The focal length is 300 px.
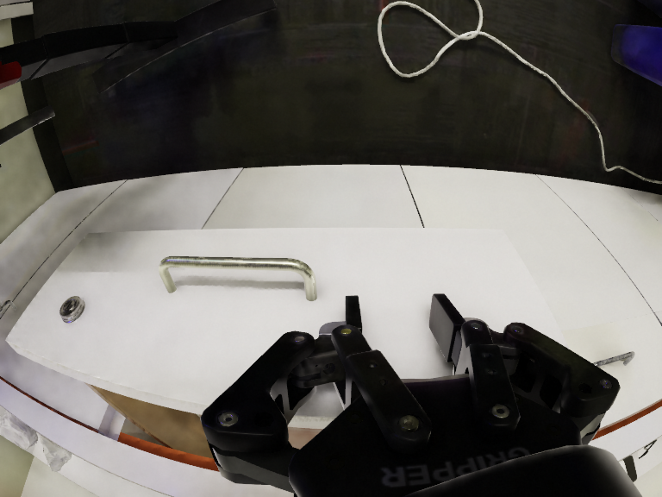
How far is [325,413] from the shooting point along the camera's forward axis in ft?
0.418

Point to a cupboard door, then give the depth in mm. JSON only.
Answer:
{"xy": [633, 235], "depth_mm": 503}

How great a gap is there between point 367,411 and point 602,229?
31.16 inches

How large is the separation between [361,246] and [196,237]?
5.50 inches

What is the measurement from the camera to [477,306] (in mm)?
173

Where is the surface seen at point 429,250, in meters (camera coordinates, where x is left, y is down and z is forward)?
(-0.074, 0.002, 0.219)

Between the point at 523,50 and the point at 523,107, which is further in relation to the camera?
the point at 523,107

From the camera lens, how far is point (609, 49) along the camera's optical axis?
0.535 metres

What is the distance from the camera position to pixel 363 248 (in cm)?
22.4

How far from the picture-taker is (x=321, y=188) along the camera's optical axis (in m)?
0.678

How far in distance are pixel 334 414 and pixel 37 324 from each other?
0.244 m

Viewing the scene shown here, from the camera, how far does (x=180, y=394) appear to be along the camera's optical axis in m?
0.133

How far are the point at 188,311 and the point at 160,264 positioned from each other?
3.5 cm

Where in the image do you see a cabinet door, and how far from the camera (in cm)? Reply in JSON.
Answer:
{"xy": [28, 236], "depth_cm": 59.9}

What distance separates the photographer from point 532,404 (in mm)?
70

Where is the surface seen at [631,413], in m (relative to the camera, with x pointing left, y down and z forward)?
(-0.386, 0.212, 0.209)

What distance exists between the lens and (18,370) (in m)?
0.277

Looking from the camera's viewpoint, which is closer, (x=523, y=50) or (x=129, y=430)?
(x=129, y=430)
